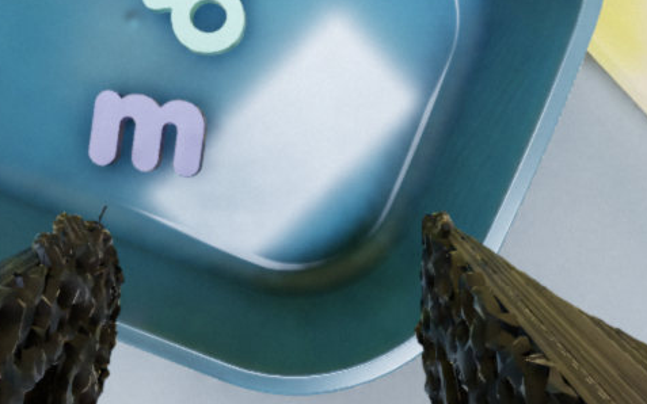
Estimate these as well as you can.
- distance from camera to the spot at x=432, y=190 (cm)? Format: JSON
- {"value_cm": 21.9}
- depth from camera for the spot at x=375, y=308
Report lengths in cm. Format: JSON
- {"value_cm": 19.8}
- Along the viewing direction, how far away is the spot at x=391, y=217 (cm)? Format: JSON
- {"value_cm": 22.9}
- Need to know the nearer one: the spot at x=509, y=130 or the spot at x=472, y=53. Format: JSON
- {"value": "spot at x=509, y=130"}
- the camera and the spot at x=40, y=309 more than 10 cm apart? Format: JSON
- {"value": false}
